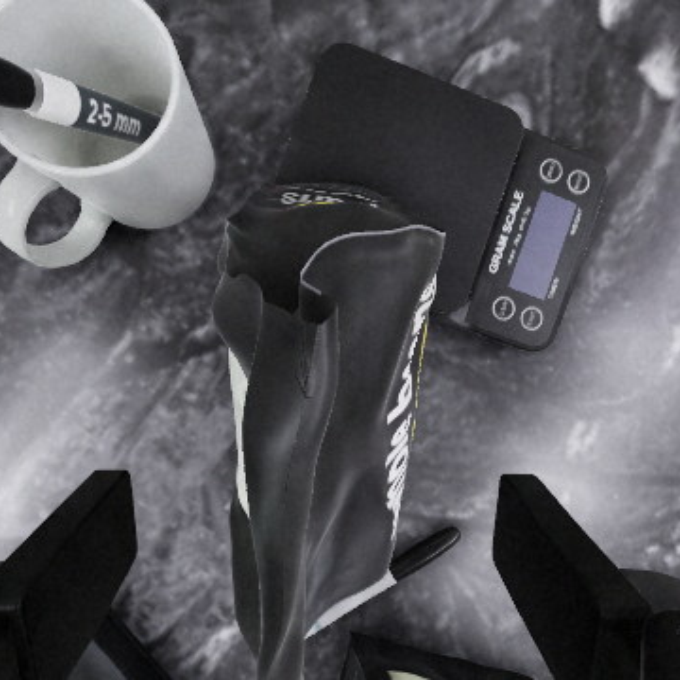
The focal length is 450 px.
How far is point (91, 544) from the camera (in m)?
0.079
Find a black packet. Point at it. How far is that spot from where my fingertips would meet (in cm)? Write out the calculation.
Where the fingertips would meet: at (316, 492), depth ≈ 10.8 cm
Black packet: at (327, 412), depth ≈ 5.8 cm
Forward = object depth - fingertip depth = 5.8 - 10.8 = -5.0 cm
Right of the fingertips ≈ 0.2 cm
Down from the fingertips ≈ -2.7 cm
Total distance = √(forward² + right² + down²) = √((-5.0)² + 0.2² + (-2.7)²) = 5.7 cm
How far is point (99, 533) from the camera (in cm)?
8.2
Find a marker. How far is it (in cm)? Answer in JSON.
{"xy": [80, 114], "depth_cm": 19.8}
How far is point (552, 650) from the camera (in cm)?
7.3
